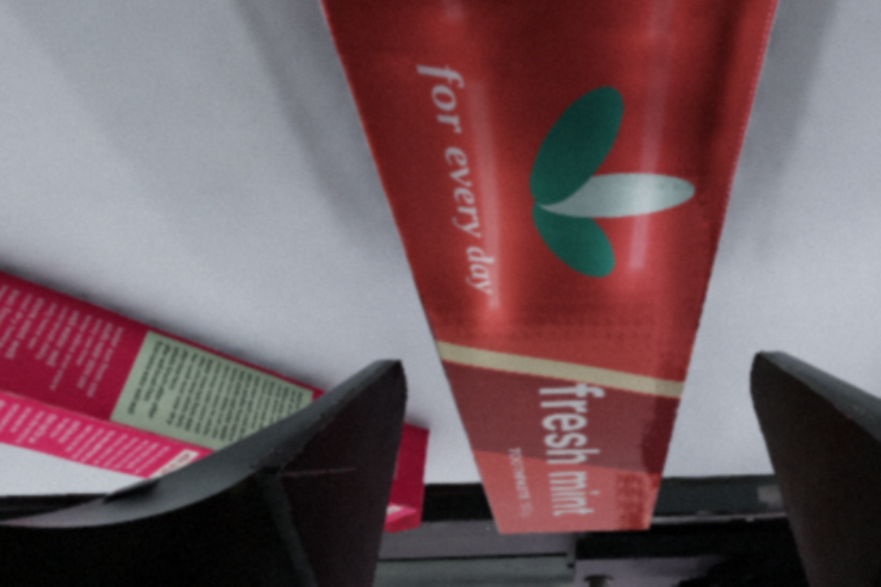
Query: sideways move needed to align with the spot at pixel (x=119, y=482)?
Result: 189 millimetres left
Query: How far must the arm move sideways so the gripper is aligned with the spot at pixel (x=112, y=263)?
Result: 117 millimetres left
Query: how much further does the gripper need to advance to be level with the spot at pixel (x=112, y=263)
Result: 29 millimetres
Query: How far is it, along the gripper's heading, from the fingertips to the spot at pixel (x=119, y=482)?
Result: 33 millimetres
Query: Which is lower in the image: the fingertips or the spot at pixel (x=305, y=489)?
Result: the spot at pixel (x=305, y=489)
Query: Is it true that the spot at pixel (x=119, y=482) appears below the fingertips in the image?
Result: yes
